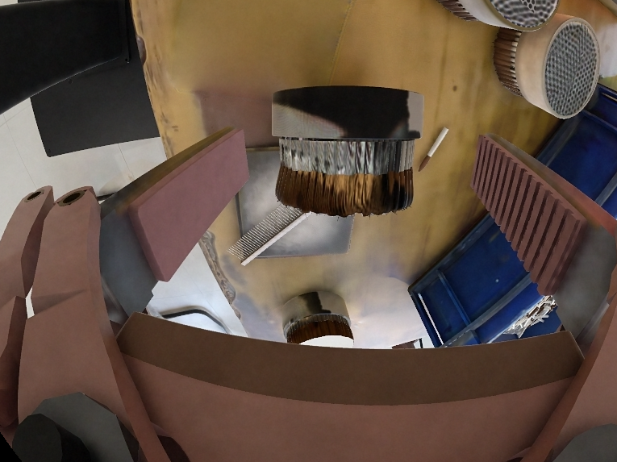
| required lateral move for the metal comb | Left |
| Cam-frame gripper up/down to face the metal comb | Down |
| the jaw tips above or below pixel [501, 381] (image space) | Above |
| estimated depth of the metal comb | 24.4 centimetres |
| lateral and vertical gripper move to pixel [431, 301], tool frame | Right: 9.0 centimetres, down: 22.7 centimetres |
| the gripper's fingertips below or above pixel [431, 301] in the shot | Above |
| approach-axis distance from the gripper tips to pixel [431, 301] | 12.5 centimetres |
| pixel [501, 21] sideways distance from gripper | Right: 8.1 centimetres |
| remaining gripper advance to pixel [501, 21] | 6.1 centimetres |
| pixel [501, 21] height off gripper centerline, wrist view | Up: 6.3 centimetres |
